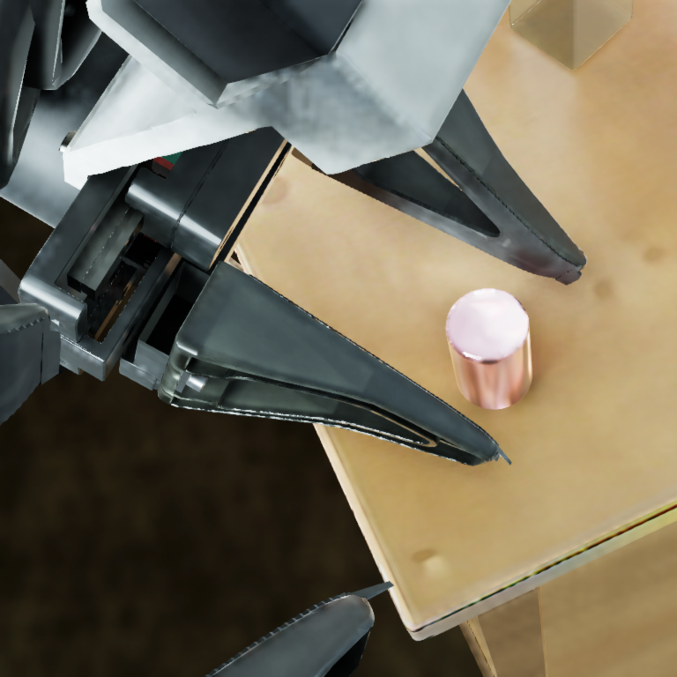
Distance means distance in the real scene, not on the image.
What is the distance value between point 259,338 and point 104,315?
2.18 inches

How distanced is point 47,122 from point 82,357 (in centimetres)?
4.8

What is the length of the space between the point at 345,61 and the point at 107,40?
8.9 centimetres

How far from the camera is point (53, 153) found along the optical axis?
9.06 inches

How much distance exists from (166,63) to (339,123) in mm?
28

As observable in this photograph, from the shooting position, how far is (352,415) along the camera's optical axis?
0.26 meters

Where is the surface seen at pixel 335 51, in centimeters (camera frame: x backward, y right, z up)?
(-15.4, 0.0, 3.8)

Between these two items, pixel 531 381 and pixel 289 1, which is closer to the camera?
pixel 289 1

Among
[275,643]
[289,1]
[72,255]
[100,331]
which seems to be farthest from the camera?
[100,331]

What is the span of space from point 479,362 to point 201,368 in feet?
0.21

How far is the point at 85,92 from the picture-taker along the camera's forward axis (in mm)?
226

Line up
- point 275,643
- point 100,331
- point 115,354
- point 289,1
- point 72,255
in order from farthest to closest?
point 100,331 → point 115,354 → point 72,255 → point 289,1 → point 275,643

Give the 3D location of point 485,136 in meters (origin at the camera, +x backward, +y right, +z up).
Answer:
(-0.251, 0.032, 0.044)

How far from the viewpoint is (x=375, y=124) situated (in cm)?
16.4

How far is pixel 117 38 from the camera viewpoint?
0.561ft

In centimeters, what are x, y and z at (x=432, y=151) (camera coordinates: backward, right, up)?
(-25.1, 2.0, 4.1)

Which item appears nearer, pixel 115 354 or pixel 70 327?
pixel 70 327

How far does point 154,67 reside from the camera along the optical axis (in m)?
0.17

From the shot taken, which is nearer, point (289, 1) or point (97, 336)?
point (289, 1)

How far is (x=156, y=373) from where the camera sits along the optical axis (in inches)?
9.99

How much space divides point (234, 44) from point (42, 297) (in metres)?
0.07

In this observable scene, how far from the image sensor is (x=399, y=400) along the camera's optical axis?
0.782 ft

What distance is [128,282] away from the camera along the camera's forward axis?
265 mm
